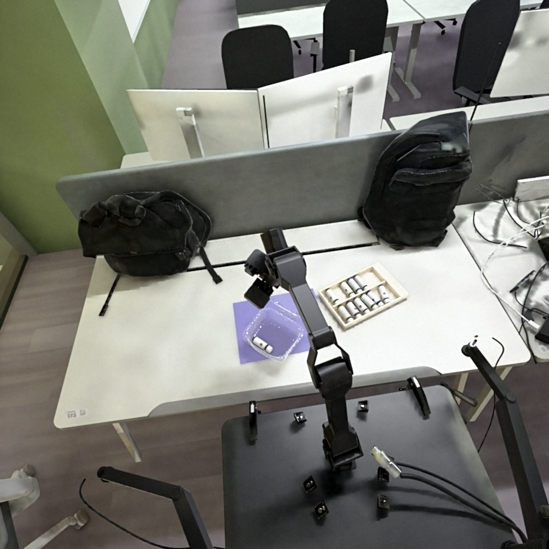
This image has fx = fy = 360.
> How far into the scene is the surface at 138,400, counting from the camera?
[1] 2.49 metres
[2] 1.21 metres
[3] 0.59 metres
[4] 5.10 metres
2
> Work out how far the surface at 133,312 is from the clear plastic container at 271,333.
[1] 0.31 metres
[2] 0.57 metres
2
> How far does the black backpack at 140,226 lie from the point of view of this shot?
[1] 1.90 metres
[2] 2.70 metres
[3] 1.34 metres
3
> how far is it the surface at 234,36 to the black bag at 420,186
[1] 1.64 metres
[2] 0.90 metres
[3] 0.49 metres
1
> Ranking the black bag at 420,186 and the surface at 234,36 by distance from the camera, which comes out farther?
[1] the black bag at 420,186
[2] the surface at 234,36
2
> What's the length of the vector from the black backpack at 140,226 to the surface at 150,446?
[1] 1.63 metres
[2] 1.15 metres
2
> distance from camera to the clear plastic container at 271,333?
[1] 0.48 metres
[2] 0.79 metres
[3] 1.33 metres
3
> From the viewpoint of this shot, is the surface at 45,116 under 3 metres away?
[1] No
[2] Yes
2
